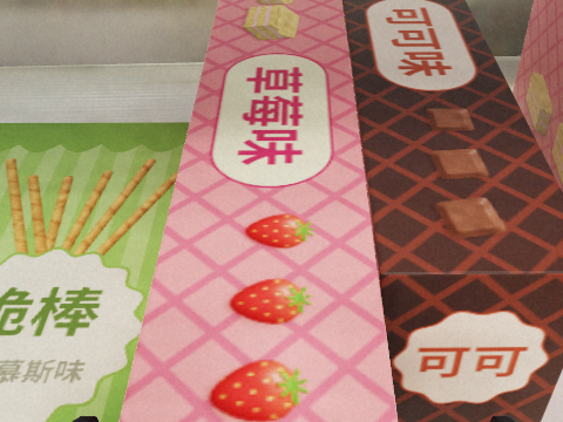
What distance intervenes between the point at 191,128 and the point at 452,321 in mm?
72

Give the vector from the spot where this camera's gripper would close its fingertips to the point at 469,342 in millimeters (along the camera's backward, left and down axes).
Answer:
(-15, -34, -14)

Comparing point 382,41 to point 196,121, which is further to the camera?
point 382,41

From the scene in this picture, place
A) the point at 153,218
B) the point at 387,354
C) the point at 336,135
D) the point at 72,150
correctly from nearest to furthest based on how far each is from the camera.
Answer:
1. the point at 387,354
2. the point at 336,135
3. the point at 153,218
4. the point at 72,150

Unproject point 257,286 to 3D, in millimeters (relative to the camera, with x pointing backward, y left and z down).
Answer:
(-112, 4, 13)

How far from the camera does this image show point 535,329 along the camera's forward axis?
0.12 m

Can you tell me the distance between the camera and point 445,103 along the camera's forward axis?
6.16 inches

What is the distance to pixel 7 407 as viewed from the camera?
5.62 inches

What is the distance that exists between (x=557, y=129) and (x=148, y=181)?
16.3cm

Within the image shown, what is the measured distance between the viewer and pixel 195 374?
98 millimetres

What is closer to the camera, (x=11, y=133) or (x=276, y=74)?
(x=276, y=74)

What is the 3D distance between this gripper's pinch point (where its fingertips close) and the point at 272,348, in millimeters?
20

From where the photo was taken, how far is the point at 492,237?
0.12 m

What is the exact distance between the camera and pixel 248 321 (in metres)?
0.11

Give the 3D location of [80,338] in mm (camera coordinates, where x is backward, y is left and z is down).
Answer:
(-157, 48, 30)

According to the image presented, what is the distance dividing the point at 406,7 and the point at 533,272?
0.380 feet

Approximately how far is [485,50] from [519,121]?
0.04 metres

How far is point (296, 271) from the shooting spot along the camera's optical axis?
0.375ft

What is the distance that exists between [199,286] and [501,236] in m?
0.06

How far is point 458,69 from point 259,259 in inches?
3.40

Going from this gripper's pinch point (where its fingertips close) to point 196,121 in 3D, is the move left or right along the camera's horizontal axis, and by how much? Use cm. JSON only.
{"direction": "left", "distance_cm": 2.2}

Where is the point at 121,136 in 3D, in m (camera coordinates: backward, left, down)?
(-0.223, 0.054, -0.025)

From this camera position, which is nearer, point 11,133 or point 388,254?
point 388,254

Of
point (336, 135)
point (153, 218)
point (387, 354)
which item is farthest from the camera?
point (153, 218)

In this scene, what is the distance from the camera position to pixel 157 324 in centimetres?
10.6

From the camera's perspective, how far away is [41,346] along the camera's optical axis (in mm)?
155
